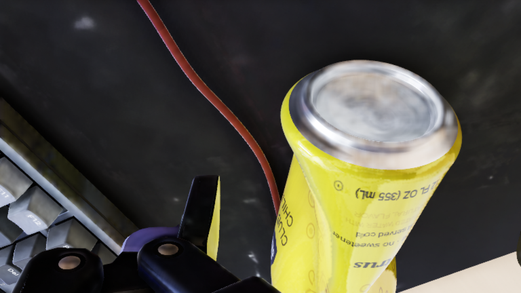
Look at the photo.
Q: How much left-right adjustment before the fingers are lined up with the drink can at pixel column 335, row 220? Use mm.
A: left by 6
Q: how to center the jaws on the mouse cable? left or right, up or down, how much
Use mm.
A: left by 73 / up by 42
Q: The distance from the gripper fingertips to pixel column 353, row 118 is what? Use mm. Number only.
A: 42
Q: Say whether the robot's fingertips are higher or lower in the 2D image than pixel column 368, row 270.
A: higher
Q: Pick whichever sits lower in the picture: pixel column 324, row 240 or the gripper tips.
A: pixel column 324, row 240
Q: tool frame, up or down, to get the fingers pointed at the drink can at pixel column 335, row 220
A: down
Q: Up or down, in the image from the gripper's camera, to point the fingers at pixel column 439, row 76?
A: up
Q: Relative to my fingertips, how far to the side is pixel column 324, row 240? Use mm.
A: left by 7
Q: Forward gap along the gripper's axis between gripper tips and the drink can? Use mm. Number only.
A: 15
